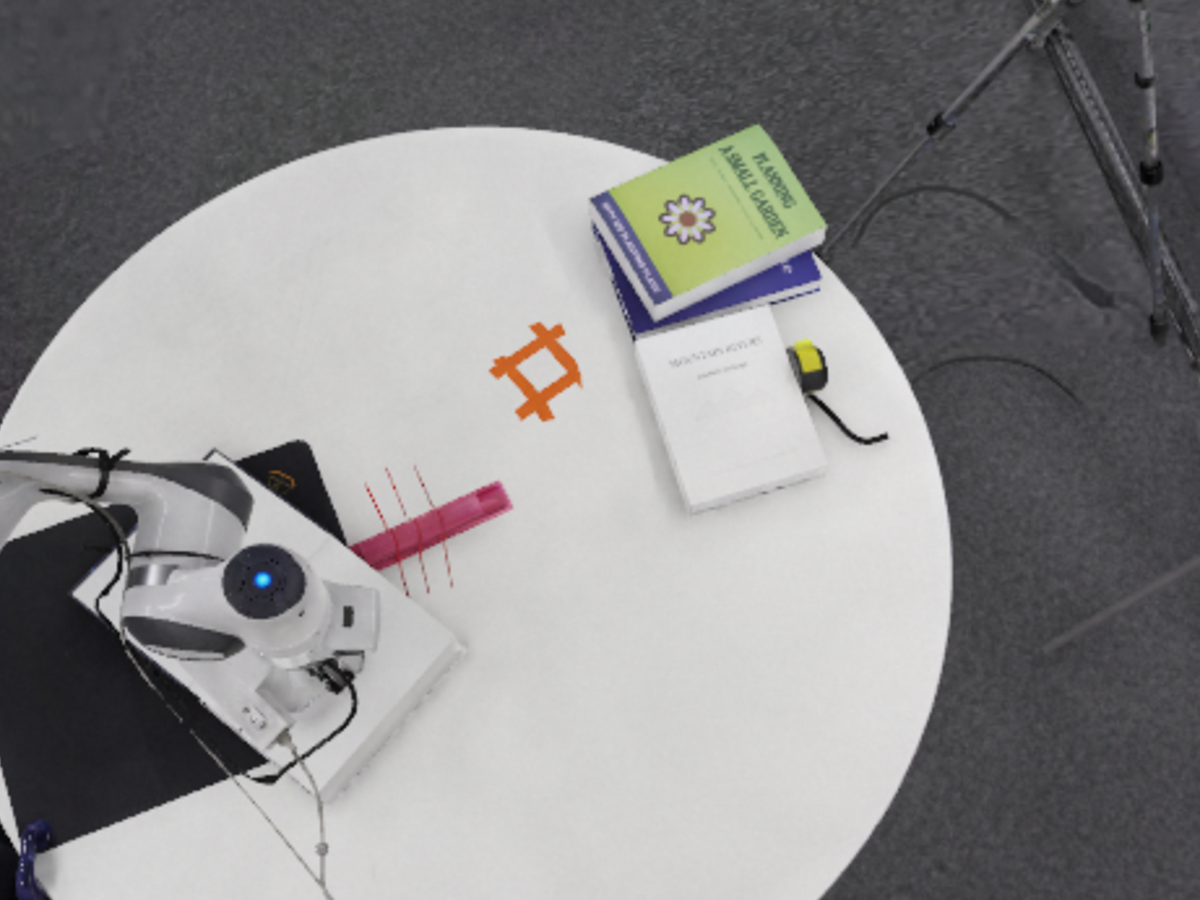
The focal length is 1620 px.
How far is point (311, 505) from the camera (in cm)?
198.0
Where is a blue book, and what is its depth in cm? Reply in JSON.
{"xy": [782, 277], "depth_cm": 212.3}
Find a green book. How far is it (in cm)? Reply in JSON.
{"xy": [714, 206], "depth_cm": 210.4}
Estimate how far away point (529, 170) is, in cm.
220.3
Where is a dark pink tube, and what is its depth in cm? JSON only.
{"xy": [438, 526], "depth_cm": 195.8}
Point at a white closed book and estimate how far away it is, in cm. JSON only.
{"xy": [704, 414], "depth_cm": 202.9}
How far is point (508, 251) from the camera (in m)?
2.149
